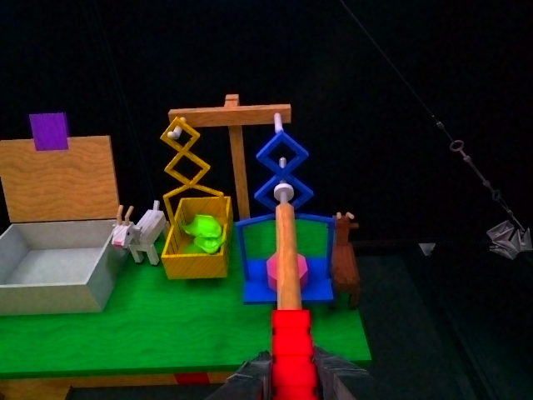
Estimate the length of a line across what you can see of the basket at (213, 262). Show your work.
Real span ≈ 14.1 cm
Opposite edges: (196, 130), (197, 278)
Apparent span = √((197 - 196)² + (278 - 130)²) = 148 px
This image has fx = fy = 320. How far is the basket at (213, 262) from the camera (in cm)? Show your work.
Distance from the camera = focal length · real span / apparent span = 320 · 14.1 / 148 = 30.5 cm
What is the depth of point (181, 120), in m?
0.264
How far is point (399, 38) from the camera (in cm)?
37.0
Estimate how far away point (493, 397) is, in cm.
35.3
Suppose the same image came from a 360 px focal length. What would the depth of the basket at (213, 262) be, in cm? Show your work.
Distance from the camera = focal length · real span / apparent span = 360 · 14.1 / 148 = 34.3 cm
